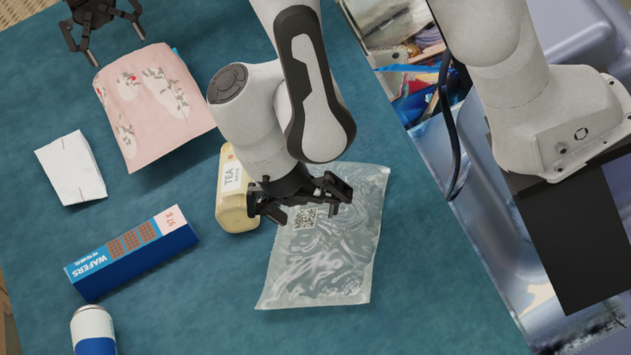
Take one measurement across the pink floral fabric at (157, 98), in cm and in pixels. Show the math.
Real size ~ 16.2 cm
Edges: (110, 123), (194, 79)
Size in the image = sqrt((194 - 110)**2 + (123 - 79)**2) = 95 px
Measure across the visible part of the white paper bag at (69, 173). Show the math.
Real size ~ 8.4 cm
Edges: (51, 183), (95, 161)
Size in the image = sqrt((95 - 51)**2 + (183 - 161)**2) = 49 px
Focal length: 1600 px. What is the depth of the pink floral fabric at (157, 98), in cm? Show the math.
Depth = focal length * real size / size in the image = 1600 * 16.2 / 95 = 272.8 cm
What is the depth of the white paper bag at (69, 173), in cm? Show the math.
Depth = focal length * real size / size in the image = 1600 * 8.4 / 49 = 274.3 cm
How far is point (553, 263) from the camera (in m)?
2.542
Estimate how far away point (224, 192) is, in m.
2.542
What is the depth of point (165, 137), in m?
2.675
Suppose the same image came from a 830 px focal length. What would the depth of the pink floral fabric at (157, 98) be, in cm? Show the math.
Depth = focal length * real size / size in the image = 830 * 16.2 / 95 = 141.5 cm
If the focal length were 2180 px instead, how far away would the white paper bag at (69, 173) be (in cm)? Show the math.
Depth = focal length * real size / size in the image = 2180 * 8.4 / 49 = 373.7 cm
